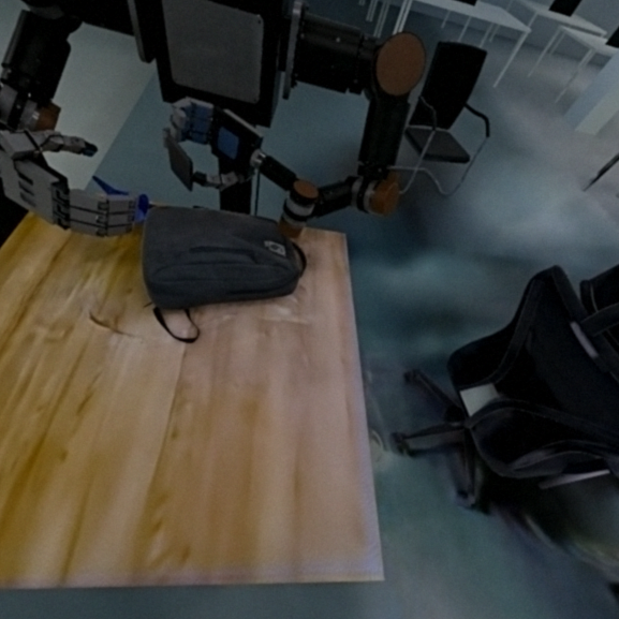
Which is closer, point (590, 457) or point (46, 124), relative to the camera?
point (46, 124)

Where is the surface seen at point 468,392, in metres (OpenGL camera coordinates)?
(0.593, -0.314, -1.138)

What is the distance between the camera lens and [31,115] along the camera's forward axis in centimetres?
77.9

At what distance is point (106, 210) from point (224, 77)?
47.3 cm

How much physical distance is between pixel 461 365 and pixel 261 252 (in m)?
0.968

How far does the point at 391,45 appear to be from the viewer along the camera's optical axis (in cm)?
75.9

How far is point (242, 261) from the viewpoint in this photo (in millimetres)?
807

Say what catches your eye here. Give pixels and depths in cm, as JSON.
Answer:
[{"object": "grey backpack", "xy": [210, 252], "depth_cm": 76.8}, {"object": "office chair", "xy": [539, 388], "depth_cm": 95.4}]

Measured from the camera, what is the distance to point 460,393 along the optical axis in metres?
1.173

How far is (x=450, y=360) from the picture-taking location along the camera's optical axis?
1306mm

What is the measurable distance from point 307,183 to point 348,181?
0.658 ft

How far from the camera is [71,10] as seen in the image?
29.32 inches

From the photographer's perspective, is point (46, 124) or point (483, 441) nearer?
point (46, 124)

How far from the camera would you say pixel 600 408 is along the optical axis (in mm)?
759

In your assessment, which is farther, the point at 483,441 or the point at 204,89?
the point at 483,441

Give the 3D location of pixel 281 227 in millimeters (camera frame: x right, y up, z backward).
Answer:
(-79, 216, -812)

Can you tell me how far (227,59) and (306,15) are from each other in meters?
0.214

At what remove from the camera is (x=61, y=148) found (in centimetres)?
61.0
